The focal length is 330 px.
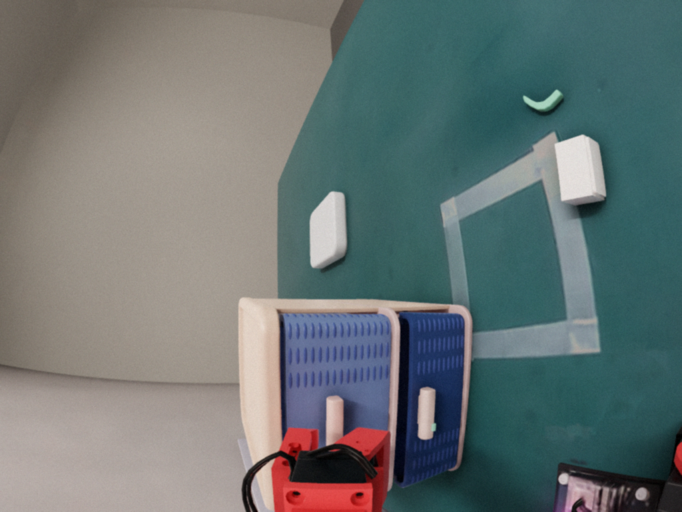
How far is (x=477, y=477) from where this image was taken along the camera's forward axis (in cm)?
19.6

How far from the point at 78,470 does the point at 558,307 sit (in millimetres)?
651

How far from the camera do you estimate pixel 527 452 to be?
0.161 metres

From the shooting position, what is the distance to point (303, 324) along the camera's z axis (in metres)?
0.184

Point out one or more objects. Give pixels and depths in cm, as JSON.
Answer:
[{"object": "white block", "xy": [576, 176], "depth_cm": 13.5}]

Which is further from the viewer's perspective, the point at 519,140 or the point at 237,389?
the point at 237,389

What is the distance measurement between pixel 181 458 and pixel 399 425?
0.466m

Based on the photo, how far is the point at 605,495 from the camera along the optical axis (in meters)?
0.094

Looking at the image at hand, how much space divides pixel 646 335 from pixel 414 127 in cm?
26.8

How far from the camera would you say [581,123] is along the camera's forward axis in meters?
0.141

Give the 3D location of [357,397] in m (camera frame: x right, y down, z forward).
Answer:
(0.010, 0.086, 0.191)

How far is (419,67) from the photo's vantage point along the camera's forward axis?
295 mm

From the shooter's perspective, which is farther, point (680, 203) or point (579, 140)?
point (579, 140)

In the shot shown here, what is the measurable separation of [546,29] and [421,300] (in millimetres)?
239

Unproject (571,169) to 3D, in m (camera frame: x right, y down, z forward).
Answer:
(0.117, -0.044, 0.138)

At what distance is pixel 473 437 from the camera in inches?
8.20

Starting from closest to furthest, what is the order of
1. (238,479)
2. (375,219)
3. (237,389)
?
1. (375,219)
2. (238,479)
3. (237,389)

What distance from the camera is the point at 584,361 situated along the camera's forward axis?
138 mm
